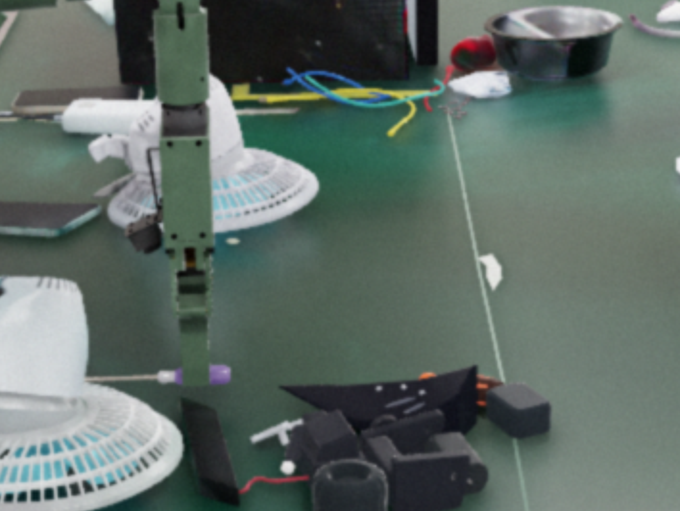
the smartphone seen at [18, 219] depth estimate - 2.2 m
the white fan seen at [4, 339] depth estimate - 1.6 m
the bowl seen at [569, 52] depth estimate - 2.6 m
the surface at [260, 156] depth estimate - 2.2 m
